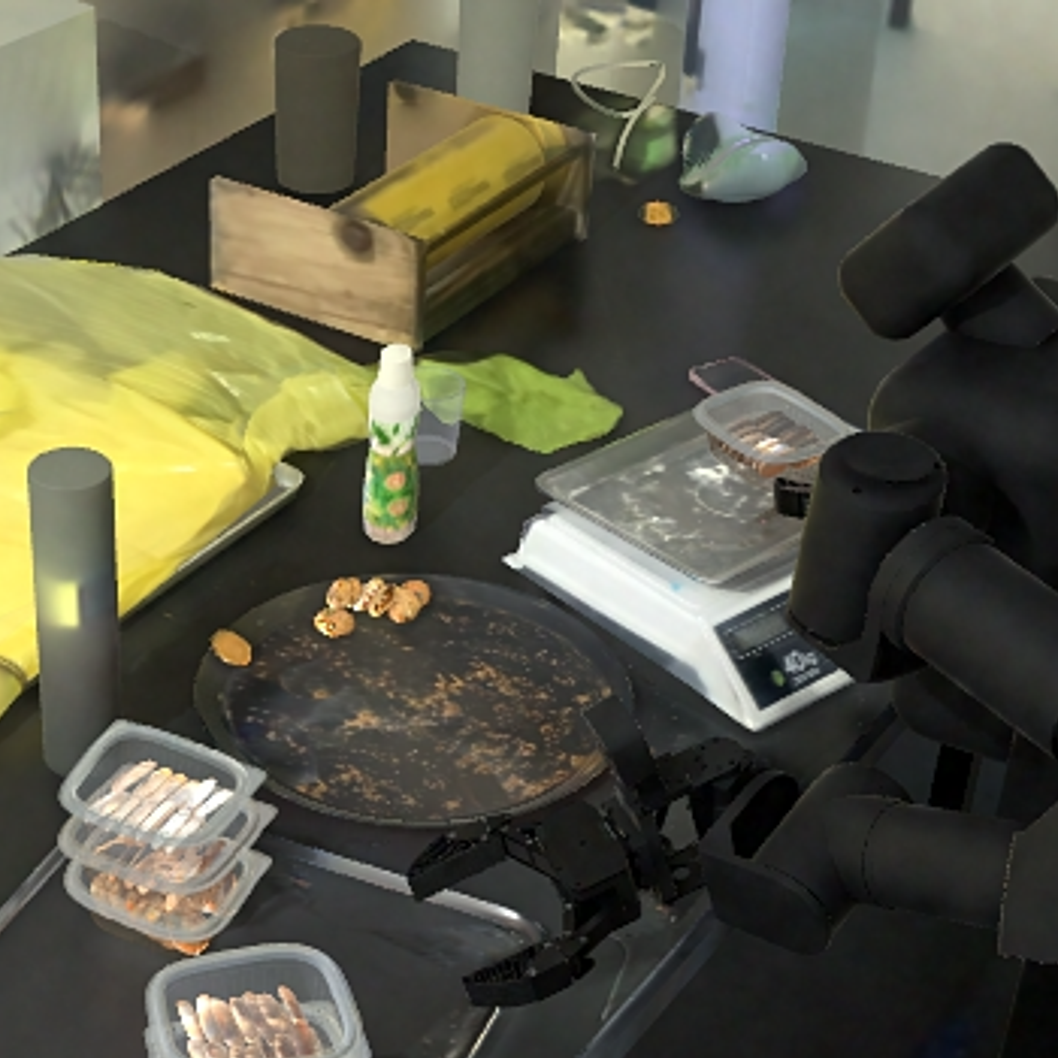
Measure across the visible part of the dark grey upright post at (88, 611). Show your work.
Physical span ≈ 6.9 cm
Endpoints: (36, 613), (117, 610)
Span in pixels = √((117 − 36)² + (613 − 610)²) = 81 px
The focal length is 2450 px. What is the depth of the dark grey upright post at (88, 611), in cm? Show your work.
Distance from the camera = focal length × physical span ÷ span in pixels = 2450 × 6.9 ÷ 81 = 208.7 cm
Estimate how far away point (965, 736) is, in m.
1.872
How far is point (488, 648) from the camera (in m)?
2.367
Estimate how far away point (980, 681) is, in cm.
156.1
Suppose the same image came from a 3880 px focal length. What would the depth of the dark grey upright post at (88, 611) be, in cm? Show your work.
Distance from the camera = focal length × physical span ÷ span in pixels = 3880 × 6.9 ÷ 81 = 330.5 cm
